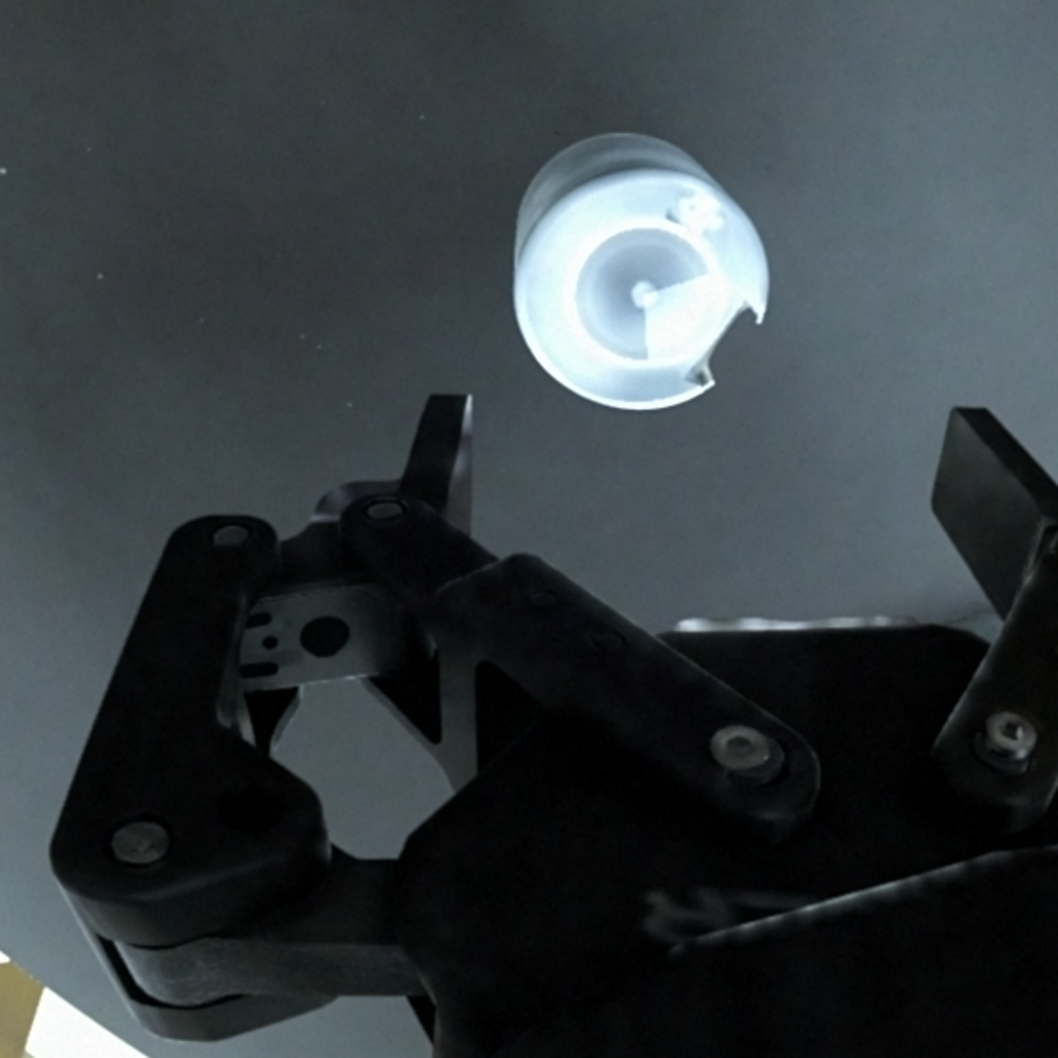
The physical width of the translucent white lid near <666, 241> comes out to 5.7 centimetres.
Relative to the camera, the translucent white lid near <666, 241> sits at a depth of 20.6 centimetres.
